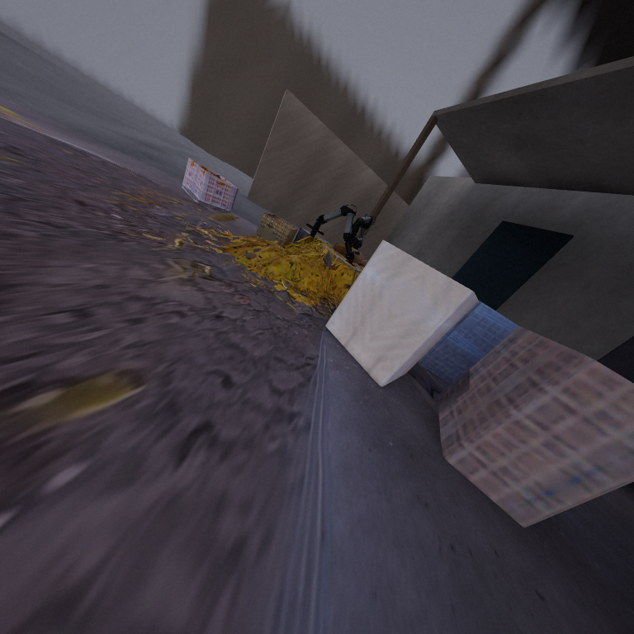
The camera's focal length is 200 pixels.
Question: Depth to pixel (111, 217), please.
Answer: 120 cm

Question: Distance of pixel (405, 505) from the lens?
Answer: 60 cm

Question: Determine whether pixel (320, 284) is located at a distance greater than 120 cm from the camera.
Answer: yes

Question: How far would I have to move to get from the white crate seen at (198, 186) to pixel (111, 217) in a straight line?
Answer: 111 cm

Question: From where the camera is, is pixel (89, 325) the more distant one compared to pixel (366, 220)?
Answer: no

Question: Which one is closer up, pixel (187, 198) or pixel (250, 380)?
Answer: pixel (250, 380)

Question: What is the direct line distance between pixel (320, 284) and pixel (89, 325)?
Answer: 134 cm

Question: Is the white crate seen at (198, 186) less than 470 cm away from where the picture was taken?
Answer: yes

